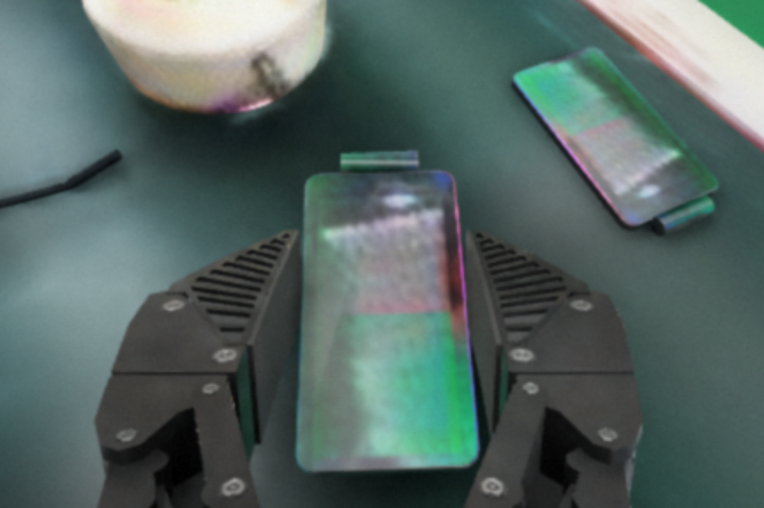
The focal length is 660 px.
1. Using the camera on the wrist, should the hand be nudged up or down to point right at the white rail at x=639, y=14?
up
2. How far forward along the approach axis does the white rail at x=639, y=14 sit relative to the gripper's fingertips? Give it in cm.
approximately 16.5cm
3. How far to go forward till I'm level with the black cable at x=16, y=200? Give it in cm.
approximately 6.9cm
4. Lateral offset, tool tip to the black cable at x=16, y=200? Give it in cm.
left 15.1cm
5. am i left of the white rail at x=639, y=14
yep
